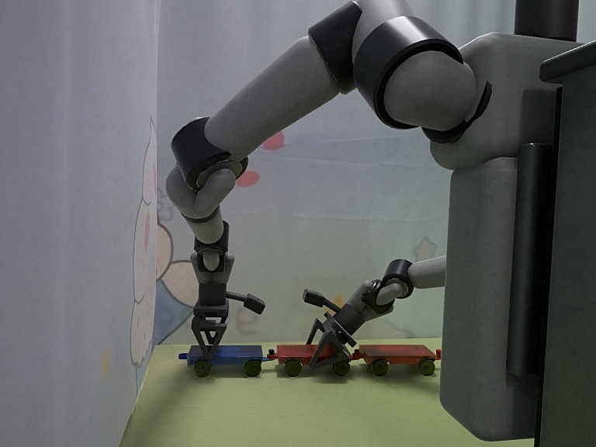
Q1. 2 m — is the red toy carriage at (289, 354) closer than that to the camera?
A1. Yes.

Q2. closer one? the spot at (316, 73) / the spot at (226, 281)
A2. The spot at (316, 73).

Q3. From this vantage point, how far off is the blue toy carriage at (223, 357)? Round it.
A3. About 0.91 m.

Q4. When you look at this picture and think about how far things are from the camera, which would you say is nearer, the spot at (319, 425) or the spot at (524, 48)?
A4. The spot at (524, 48).

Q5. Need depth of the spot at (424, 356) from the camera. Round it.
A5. About 0.96 m.

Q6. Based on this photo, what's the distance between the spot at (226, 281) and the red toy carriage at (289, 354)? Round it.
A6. About 0.20 m.

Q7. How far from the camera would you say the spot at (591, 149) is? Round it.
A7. About 0.36 m.

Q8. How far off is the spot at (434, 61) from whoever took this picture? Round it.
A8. About 0.41 m.

